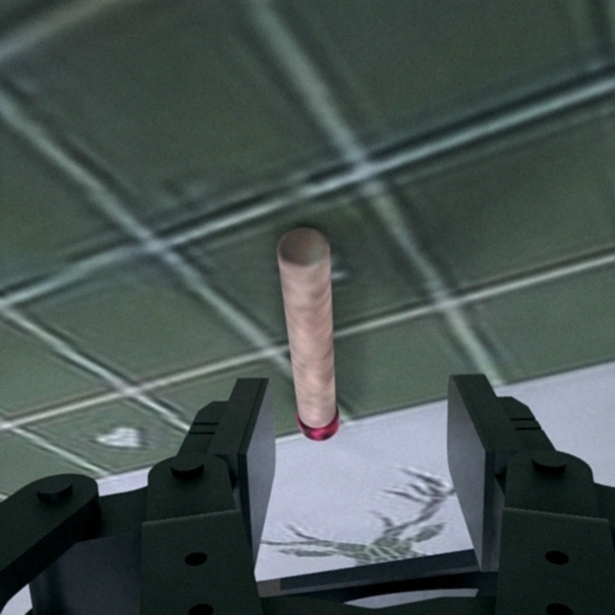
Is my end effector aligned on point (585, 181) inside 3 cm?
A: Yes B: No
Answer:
B
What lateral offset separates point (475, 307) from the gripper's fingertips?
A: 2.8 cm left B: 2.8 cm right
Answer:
B
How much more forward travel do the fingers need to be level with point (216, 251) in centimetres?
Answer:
1.5 cm
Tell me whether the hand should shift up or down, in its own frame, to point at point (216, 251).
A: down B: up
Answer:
B
